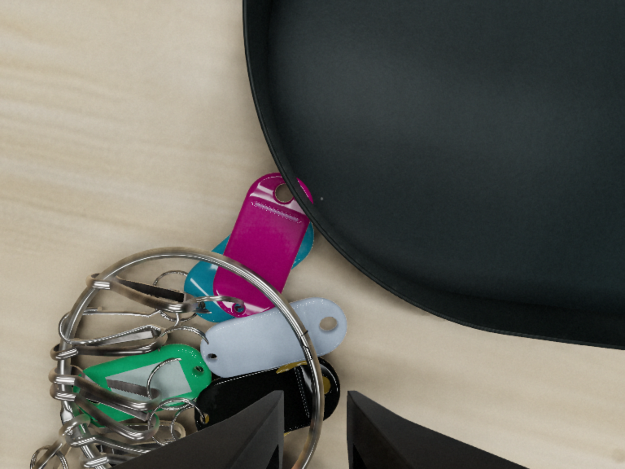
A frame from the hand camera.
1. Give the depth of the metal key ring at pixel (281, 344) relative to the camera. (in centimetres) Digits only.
12
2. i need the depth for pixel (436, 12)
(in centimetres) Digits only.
11
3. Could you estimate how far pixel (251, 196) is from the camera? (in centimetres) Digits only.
11
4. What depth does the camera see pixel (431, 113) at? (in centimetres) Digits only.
11
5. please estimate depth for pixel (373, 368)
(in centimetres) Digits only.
12
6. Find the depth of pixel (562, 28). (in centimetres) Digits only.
11
